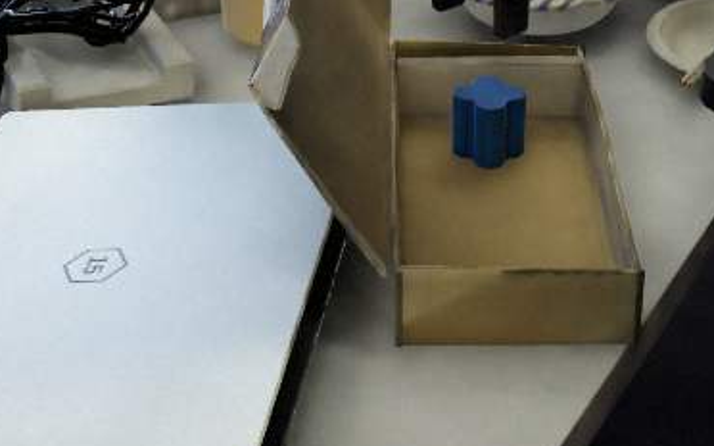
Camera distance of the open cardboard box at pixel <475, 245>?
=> 805 millimetres
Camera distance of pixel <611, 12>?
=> 1064 millimetres
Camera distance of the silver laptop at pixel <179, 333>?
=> 685 millimetres
